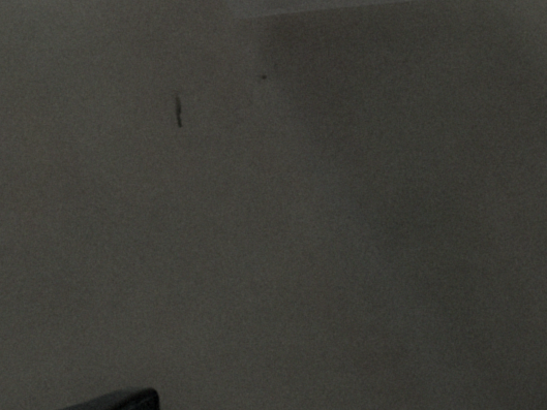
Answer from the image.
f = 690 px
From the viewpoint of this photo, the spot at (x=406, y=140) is 0.23m away.
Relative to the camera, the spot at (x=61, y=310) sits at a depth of 0.22m.
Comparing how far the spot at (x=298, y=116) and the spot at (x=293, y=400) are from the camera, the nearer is the spot at (x=293, y=400).
